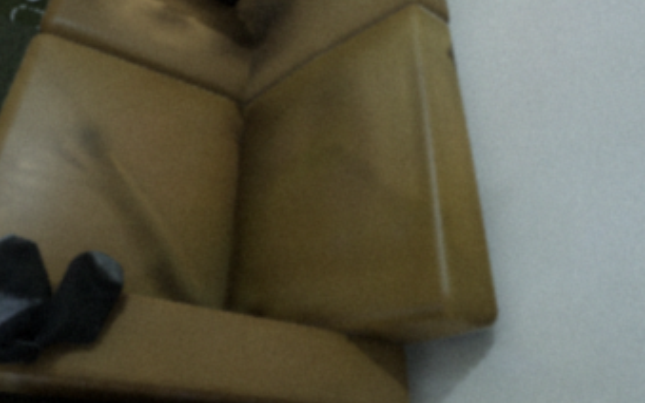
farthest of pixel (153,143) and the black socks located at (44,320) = pixel (153,143)
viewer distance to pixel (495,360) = 66.1 centimeters
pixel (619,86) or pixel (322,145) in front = pixel (619,86)
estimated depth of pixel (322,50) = 94.8 centimeters
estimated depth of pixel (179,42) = 101.7 centimeters
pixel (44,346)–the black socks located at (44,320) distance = 2.8 centimeters
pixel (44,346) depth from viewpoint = 44.5 centimeters
